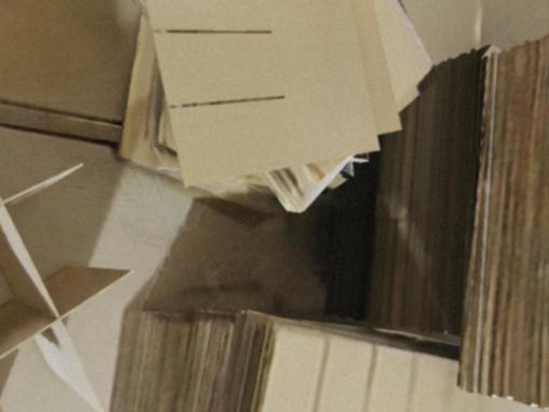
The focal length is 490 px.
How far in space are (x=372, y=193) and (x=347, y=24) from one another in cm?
28.2

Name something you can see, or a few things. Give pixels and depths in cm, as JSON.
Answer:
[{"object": "brown cardboard divider grid", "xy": [70, 291], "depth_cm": 36.6}]

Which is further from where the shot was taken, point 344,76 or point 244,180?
point 244,180

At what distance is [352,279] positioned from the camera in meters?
0.663

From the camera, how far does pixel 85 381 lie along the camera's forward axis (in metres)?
0.325

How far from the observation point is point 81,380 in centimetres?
33.9

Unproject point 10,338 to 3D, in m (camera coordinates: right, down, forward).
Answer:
(-0.173, 0.087, 0.317)

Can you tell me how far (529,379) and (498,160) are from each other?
0.672 ft

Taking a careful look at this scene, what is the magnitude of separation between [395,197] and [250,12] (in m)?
0.339

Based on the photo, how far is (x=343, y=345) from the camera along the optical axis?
1.403 feet

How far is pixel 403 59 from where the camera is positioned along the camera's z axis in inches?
18.86

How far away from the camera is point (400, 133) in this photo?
0.650 m

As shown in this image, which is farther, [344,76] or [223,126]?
[344,76]

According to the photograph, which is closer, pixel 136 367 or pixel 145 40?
pixel 145 40

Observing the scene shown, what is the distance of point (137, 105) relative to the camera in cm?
46.6

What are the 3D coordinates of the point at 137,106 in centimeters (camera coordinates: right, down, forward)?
(-13.3, -9.7, 46.6)

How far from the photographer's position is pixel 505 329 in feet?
1.481

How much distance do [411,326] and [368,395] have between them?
6.04 inches
